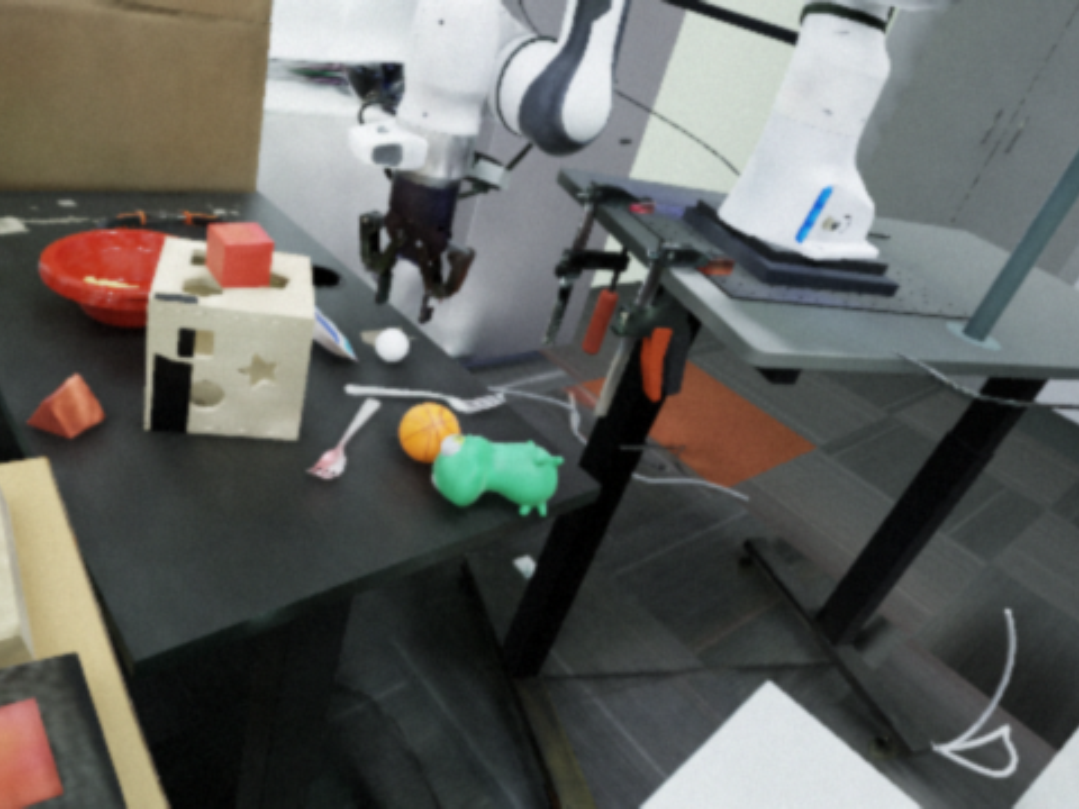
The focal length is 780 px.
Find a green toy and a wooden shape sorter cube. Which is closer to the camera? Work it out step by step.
Green toy: at (511, 475), depth ≈ 75.6 cm
Wooden shape sorter cube: at (183, 317), depth ≈ 68.6 cm
Comparison: 68.6 < 75.6
Closer to the camera: wooden shape sorter cube
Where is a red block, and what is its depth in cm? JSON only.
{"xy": [68, 419], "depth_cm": 70.3}
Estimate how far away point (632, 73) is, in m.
2.264
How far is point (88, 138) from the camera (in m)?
1.119
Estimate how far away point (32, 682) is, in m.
0.433
